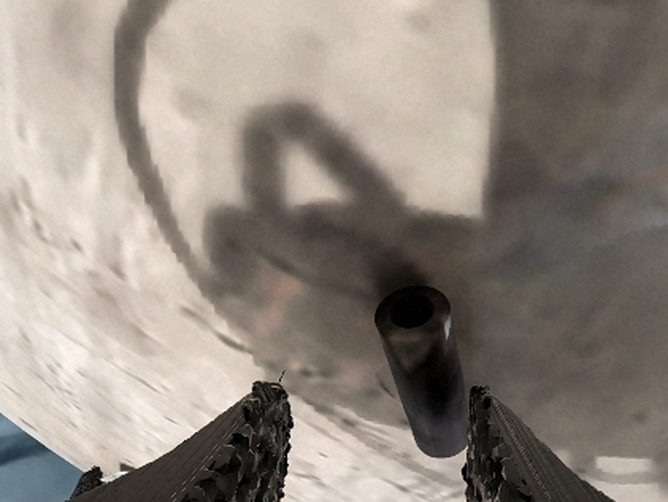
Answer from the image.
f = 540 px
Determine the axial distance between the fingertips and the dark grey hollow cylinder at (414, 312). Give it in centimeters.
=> 0.8 cm along the approach axis.
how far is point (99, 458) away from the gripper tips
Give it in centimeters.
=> The gap is 26.6 cm.
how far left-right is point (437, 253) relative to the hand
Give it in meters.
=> From here, 0.010 m right.
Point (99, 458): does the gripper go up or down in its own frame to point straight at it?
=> Move the gripper down.
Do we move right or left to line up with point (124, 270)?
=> Left, that's it.
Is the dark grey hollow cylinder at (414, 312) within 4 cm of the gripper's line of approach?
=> yes
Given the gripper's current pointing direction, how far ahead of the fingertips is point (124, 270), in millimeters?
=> 31 mm in the pointing direction.
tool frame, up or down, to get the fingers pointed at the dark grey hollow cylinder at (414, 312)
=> You'd move up.
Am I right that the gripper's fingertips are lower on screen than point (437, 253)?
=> Yes.
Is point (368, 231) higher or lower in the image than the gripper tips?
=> In the image, point (368, 231) appears higher than the gripper tips.
